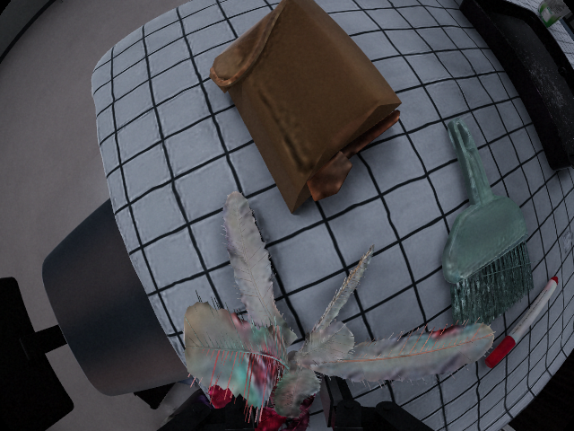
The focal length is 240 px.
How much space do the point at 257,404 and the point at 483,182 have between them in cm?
22.3

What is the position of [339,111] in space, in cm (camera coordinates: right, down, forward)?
(3.0, -5.8, 12.5)

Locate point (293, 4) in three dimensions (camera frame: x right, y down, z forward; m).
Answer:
(0.005, -0.148, 0.124)

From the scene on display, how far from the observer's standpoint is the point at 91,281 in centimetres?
40.6

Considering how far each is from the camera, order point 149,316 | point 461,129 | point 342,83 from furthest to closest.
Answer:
point 149,316, point 461,129, point 342,83

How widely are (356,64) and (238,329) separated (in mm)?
156

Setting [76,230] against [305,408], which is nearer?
[305,408]

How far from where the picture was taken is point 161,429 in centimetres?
6.4

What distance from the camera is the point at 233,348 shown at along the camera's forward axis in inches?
2.81

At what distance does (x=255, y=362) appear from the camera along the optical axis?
78mm

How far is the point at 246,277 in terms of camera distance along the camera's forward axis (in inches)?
5.66

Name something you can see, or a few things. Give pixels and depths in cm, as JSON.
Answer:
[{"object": "brown package", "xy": [289, 74], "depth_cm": 13.0}, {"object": "green hand brush", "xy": [481, 228], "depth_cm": 15.6}]

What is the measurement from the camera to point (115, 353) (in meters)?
0.392

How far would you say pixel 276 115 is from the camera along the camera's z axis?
0.450ft

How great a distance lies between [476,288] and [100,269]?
24.81 inches

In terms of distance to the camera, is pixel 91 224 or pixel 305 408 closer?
pixel 305 408

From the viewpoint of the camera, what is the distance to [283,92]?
0.133 metres

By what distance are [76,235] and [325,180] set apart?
0.594 m
